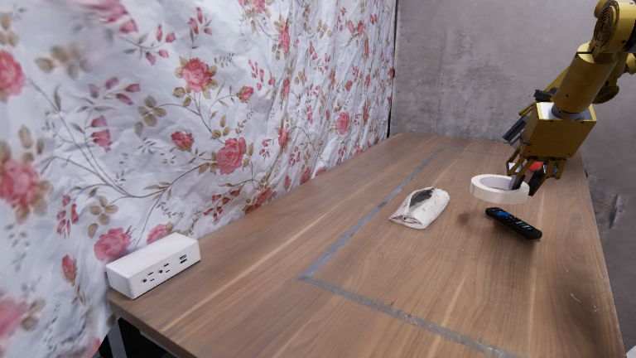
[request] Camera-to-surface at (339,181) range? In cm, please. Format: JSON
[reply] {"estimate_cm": 110.4}
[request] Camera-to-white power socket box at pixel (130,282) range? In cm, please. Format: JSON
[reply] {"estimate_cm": 56.8}
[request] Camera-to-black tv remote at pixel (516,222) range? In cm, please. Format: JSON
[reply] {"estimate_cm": 78.2}
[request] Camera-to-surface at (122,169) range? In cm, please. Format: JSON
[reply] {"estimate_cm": 59.4}
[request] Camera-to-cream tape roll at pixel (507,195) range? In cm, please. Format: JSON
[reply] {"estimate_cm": 71.4}
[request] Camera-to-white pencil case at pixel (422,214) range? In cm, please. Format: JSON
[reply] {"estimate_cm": 80.9}
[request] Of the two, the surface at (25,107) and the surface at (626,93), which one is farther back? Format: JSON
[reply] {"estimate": "surface at (626,93)"}
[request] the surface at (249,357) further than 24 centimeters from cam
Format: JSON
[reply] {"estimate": true}
